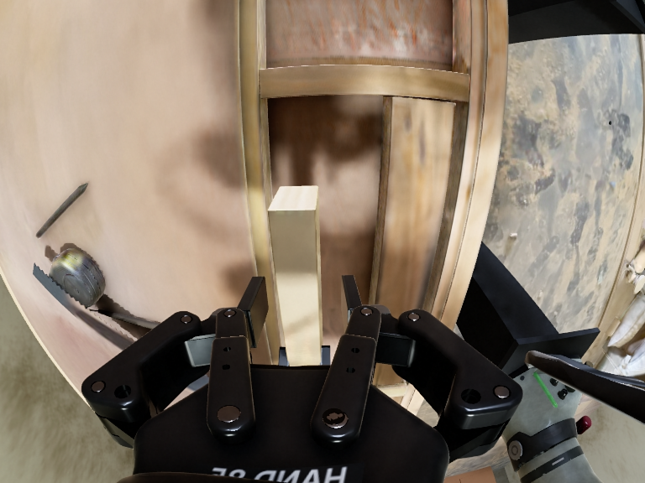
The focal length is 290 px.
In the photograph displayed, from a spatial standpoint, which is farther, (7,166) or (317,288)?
(7,166)

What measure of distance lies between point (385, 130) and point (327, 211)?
95mm

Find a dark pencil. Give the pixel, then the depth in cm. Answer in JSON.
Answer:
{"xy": [72, 199], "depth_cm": 21.7}

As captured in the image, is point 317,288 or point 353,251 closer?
point 317,288

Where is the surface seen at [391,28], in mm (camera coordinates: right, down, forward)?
(58, -179, 198)

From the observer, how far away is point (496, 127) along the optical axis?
200 mm

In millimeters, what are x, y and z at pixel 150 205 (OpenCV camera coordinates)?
(-152, -32, 230)

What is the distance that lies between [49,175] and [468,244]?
1.415ft

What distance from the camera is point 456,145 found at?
8.92 inches

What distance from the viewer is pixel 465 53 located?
184 millimetres

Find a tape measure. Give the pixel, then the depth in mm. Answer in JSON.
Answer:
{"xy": [76, 263], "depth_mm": 237}

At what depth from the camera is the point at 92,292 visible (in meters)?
0.245

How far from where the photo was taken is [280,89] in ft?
0.638

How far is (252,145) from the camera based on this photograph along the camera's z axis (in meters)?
0.213

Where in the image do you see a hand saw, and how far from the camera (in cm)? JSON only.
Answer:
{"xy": [91, 319], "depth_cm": 25.7}

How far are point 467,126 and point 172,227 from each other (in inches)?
10.42

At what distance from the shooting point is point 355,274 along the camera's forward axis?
31.3 centimetres

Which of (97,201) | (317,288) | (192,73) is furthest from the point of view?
(97,201)

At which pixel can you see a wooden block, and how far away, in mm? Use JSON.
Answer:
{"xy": [294, 276], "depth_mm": 142}

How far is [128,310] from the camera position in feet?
0.955

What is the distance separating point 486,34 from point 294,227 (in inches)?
8.39
